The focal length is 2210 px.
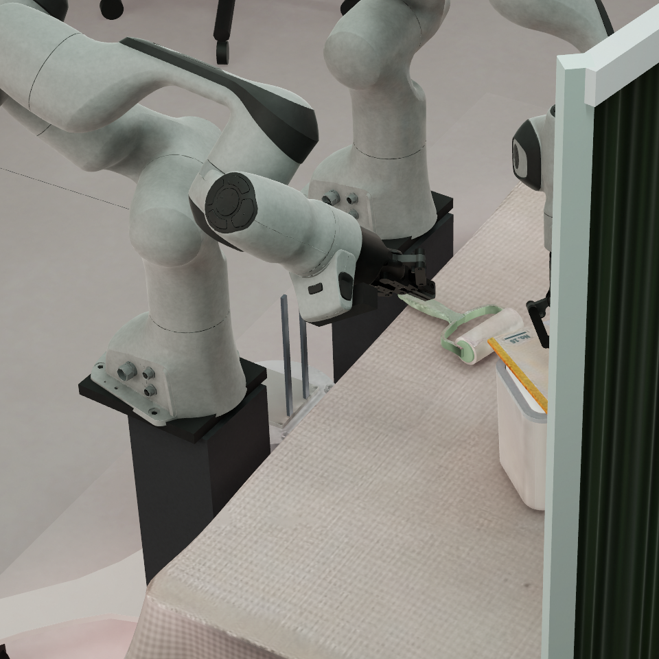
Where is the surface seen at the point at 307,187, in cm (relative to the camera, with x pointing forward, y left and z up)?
(346.2, 3.4, 22.2)

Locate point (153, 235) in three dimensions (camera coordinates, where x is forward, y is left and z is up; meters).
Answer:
(2.777, 0.221, 0.118)

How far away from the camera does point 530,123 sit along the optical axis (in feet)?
9.09

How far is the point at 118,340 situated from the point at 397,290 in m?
0.57

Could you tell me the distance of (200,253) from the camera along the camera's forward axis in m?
2.83

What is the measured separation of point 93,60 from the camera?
8.338 ft

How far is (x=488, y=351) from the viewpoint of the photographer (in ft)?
10.23

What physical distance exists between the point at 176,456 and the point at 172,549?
190 millimetres

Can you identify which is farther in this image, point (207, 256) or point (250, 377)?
point (250, 377)

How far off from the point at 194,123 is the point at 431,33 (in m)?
0.48

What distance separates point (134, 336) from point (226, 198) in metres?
0.64

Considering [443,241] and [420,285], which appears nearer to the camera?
[420,285]

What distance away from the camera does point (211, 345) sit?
2.98 meters

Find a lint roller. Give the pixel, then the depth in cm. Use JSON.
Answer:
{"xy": [470, 353], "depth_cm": 310.4}

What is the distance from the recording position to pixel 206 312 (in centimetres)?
294.6

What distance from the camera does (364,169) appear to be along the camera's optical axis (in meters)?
3.31

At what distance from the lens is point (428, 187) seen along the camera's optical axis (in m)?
3.36

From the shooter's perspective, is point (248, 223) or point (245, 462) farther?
point (245, 462)
